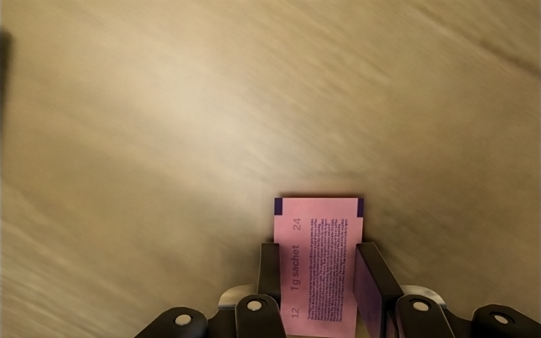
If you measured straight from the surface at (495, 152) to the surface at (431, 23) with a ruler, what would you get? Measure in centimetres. 5.4 cm
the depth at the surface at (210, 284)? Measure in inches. 5.9 in
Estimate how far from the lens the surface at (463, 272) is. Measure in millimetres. 148 mm
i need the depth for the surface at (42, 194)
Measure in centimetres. 14.0 cm
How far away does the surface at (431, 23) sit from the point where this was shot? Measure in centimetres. 12.4 cm
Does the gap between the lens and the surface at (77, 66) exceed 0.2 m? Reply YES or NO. NO
